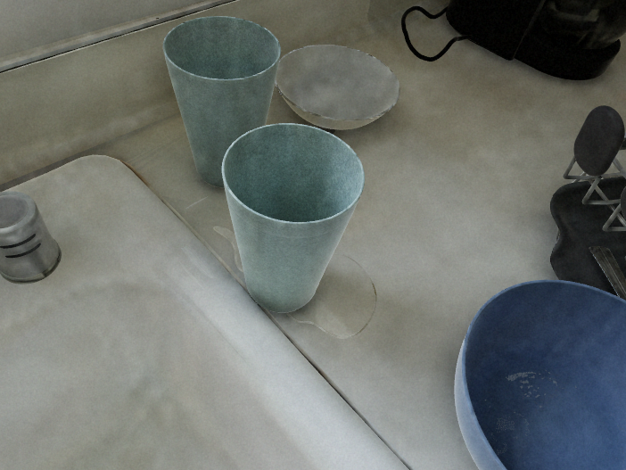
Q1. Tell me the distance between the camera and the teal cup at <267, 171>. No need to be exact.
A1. 14 inches.

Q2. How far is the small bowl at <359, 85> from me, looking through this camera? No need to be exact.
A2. 23 inches.

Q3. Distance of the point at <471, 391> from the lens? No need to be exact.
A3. 14 inches.

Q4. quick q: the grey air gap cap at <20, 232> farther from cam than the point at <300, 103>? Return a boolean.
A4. False

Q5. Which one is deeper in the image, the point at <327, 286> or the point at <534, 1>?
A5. The point at <534, 1>.

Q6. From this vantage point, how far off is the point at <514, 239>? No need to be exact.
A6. 19 inches.

